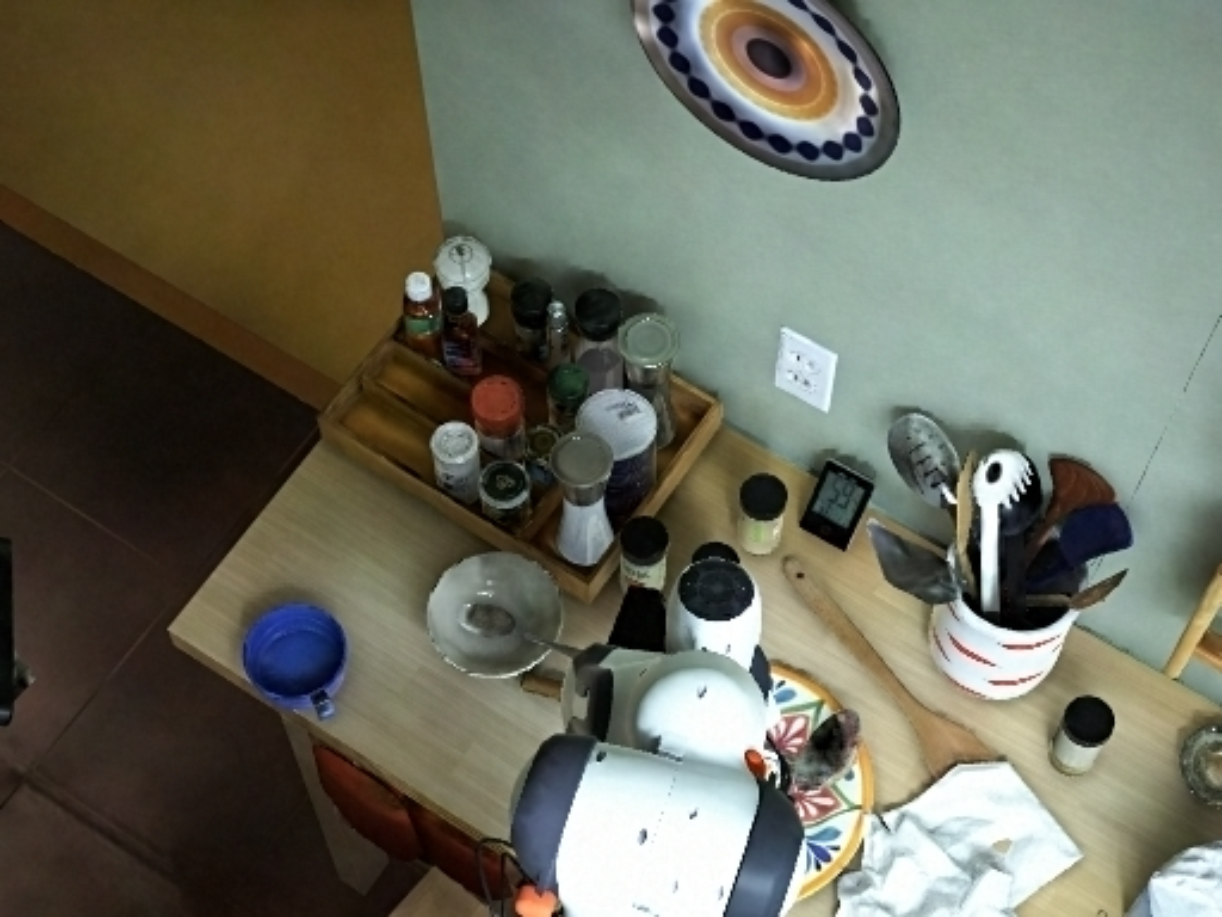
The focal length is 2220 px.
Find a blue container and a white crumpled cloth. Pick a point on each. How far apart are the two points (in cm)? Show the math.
Blue container: pixel (292, 636), depth ≈ 236.1 cm
White crumpled cloth: pixel (932, 839), depth ≈ 222.7 cm
Gap in the image plane ≈ 68.7 cm
Depth gap = 236.1 - 222.7 = 13.4 cm
Straight-line distance = √(gap in the image plane² + depth gap²) = √(68.7² + 13.4²) = 70.0 cm
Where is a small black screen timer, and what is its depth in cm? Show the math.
Pixel: (841, 485)
Edges: (814, 493), (863, 515)
Span in pixels = √((863 - 814)² + (515 - 493)²) = 54 px
Real span ≈ 5.8 cm
Depth = focal length × real span / span in pixels = 2220 × 5.8 / 54 = 238.4 cm
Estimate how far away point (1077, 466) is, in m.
2.114
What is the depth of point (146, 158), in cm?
377.9
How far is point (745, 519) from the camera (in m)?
2.338
